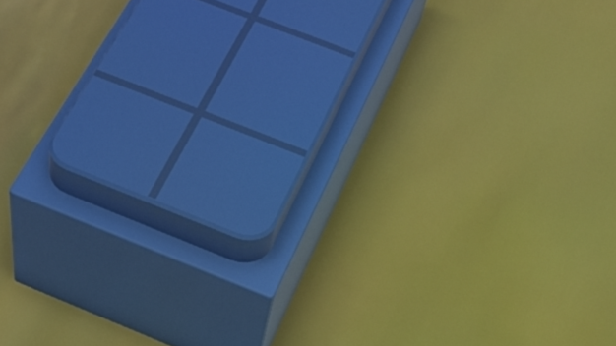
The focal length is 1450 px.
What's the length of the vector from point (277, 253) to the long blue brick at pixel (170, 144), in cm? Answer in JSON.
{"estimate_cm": 1.7}

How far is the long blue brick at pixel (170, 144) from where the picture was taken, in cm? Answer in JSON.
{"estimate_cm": 15.9}

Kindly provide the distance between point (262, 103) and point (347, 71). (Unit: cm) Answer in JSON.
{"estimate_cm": 1.2}

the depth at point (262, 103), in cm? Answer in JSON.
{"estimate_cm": 16.4}

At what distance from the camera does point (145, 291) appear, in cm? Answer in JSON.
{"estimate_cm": 16.5}

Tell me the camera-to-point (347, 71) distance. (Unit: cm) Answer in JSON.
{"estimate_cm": 16.9}

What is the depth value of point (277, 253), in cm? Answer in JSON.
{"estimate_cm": 15.9}

